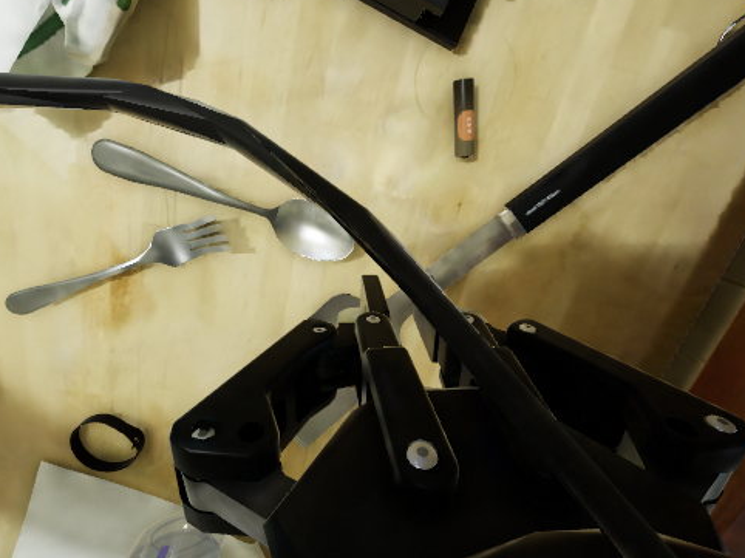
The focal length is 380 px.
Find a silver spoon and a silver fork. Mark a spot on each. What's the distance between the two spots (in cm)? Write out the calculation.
Silver spoon: pixel (322, 234), depth ≈ 28.7 cm
Silver fork: pixel (159, 251), depth ≈ 28.8 cm
Offset in the image plane ≈ 12.4 cm
Depth offset = 28.8 - 28.7 = 0.1 cm
Distance = √(offset in the image plane² + depth offset²) = √(12.4² + 0.1²) = 12.4 cm
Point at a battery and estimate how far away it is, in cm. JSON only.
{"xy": [461, 136], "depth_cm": 25.8}
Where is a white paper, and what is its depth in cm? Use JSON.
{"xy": [90, 549], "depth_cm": 40.8}
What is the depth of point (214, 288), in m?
0.307
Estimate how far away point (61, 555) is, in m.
0.410
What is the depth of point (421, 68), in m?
0.255
